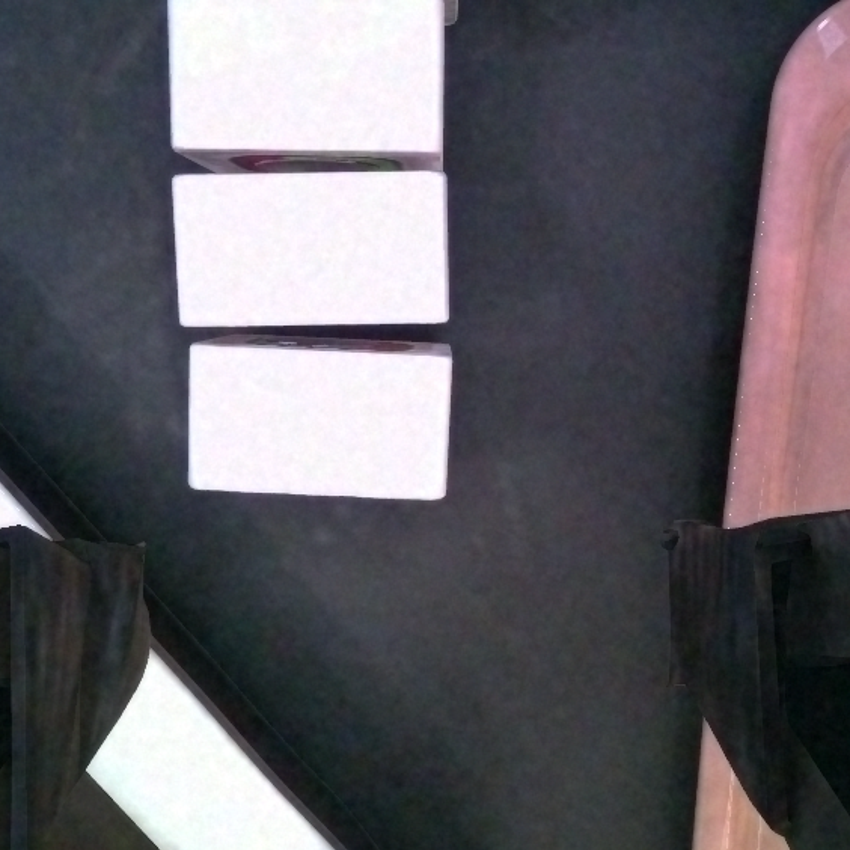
I'm about to grab the white block at pixel x=275, y=231. How wide is it (millimeters)? Probably around 20 millimeters.
How long do you think the white block at pixel x=275, y=231 is (millimeters)? It's about 37 millimeters long.
